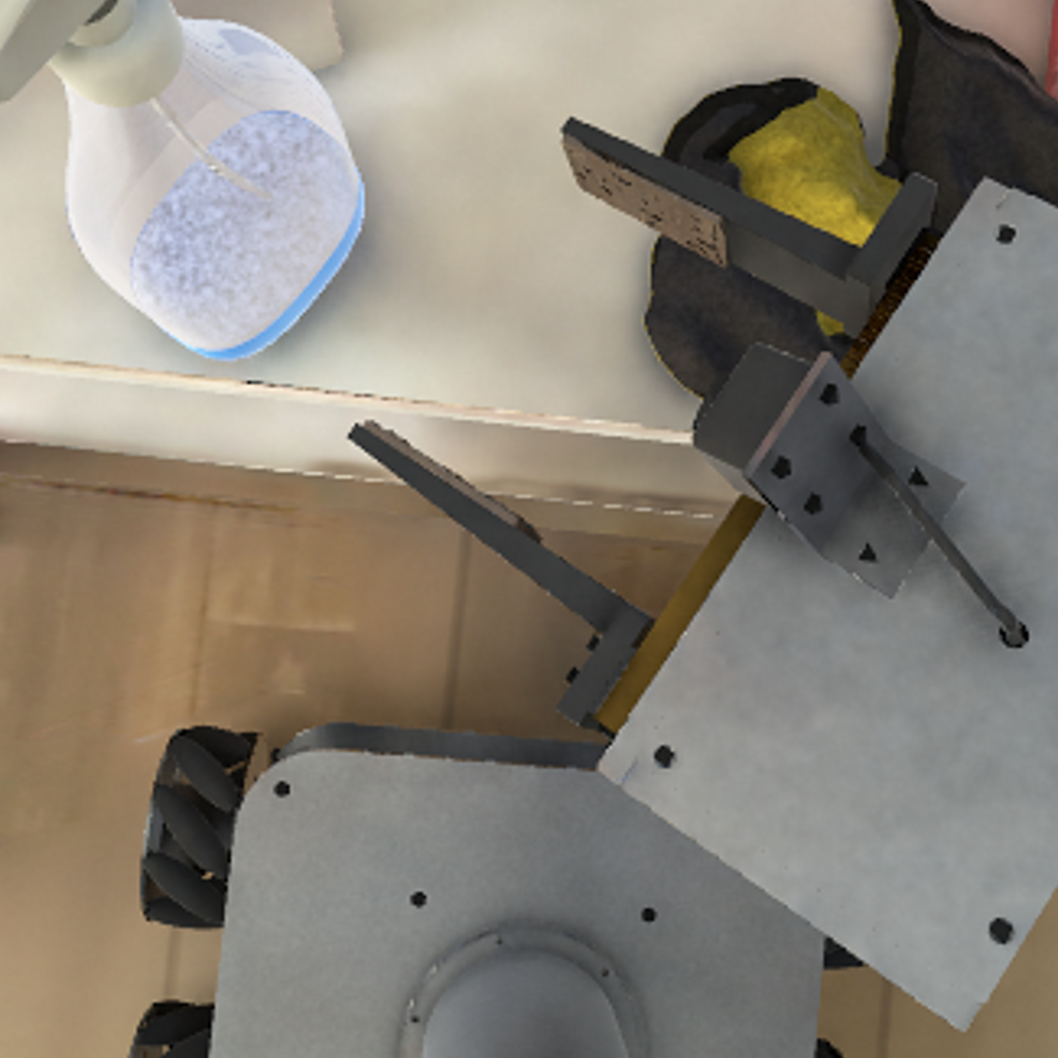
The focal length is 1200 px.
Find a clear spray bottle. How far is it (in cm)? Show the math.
Location: (249, 242)
Edges: (88, 263), (338, 112)
Apparent size = √((338 - 88)² + (263 - 112)²) = 292 px
Actual size ≈ 8.8 cm
Depth = focal length · actual size / apparent size = 1200 · 8.8 / 292 = 36.2 cm
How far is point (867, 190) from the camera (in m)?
0.475
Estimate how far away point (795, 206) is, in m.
0.475
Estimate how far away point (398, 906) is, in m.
0.956
